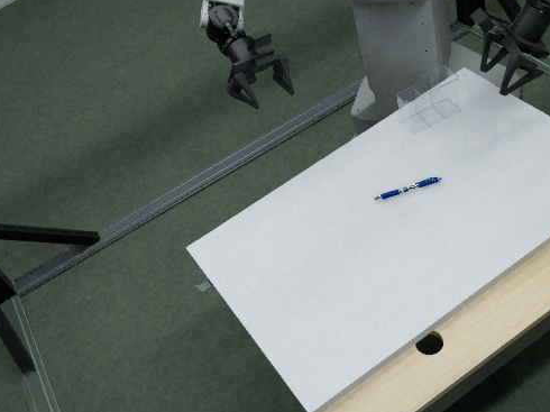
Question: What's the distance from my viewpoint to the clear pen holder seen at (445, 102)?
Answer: 5.1ft

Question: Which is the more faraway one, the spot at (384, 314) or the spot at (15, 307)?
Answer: the spot at (15, 307)

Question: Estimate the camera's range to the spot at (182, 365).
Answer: 7.0ft

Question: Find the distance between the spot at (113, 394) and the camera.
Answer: 6.9ft

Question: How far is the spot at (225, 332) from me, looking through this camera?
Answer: 7.1ft

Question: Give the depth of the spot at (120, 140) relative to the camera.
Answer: 9.7ft

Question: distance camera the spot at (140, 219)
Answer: 8.4ft

